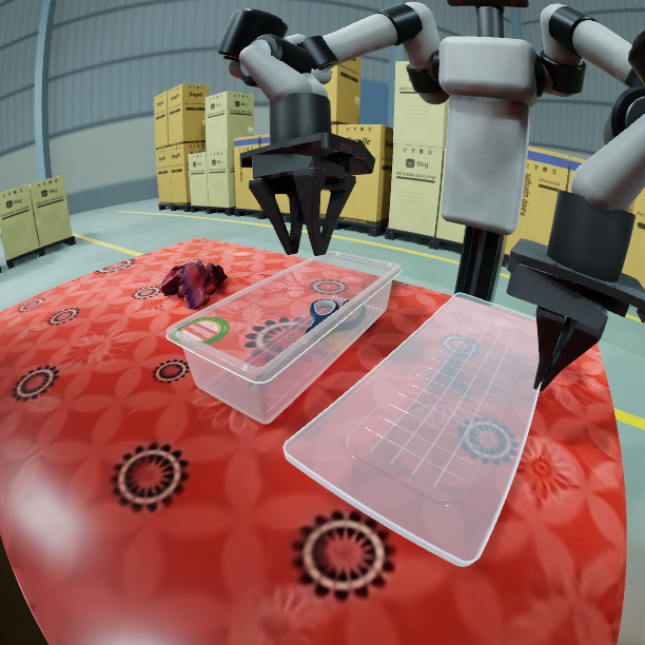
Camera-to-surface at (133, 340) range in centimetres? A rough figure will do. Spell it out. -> Thirty-seven centimetres.
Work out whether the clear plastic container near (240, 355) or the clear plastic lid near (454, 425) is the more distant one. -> The clear plastic container.
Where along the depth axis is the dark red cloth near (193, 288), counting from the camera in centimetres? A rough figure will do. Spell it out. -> Forty-four centimetres.
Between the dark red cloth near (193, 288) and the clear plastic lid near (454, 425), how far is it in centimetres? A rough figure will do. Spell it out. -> Thirty-eight centimetres.
